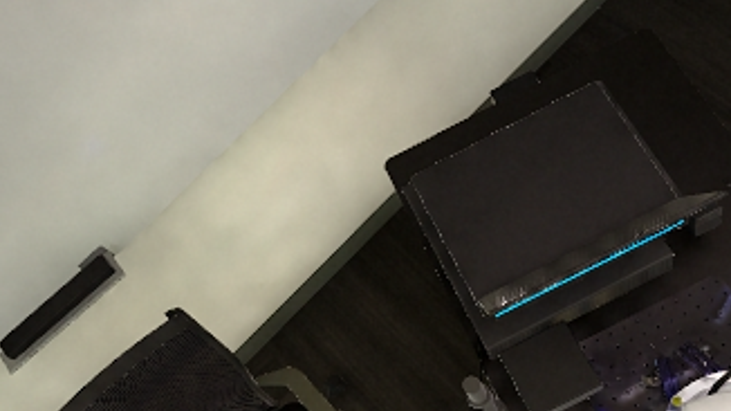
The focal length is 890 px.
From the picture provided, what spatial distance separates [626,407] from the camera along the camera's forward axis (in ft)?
4.947

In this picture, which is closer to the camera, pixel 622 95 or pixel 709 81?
pixel 622 95

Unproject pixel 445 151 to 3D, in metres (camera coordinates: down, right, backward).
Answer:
(-0.109, 0.161, -1.808)

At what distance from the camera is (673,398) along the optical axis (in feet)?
4.777

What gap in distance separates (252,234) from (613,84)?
0.936m

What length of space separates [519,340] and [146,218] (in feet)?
2.639

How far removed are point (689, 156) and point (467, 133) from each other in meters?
0.424

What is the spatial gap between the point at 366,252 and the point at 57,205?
3.846 feet

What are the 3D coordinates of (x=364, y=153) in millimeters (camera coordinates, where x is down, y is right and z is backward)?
(-135, -3, -2345)

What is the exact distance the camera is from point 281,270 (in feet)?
7.939

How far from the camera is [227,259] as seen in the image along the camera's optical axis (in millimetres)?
2196

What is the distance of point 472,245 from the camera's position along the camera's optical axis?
1.530m

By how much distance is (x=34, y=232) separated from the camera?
1641mm

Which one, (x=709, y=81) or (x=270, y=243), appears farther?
(x=709, y=81)

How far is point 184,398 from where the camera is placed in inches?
70.96

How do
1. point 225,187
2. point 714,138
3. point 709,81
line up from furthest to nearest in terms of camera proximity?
1. point 709,81
2. point 225,187
3. point 714,138

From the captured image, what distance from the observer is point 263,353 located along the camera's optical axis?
8.545ft

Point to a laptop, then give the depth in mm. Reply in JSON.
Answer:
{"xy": [528, 187], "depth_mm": 1547}
